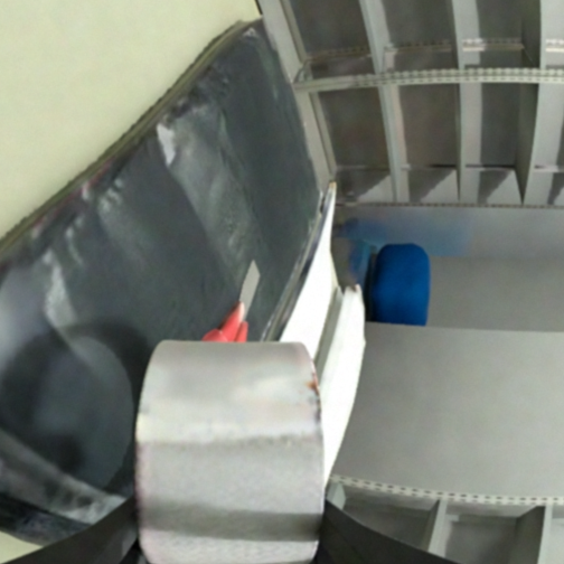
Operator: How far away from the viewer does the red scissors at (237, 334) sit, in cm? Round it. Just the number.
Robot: 26
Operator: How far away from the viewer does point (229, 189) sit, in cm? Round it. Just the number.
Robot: 25
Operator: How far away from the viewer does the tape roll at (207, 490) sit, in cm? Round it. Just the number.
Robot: 9
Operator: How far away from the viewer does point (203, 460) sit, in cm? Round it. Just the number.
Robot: 9
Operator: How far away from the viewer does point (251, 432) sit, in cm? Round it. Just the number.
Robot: 10
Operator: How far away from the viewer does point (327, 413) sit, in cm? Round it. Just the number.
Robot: 48
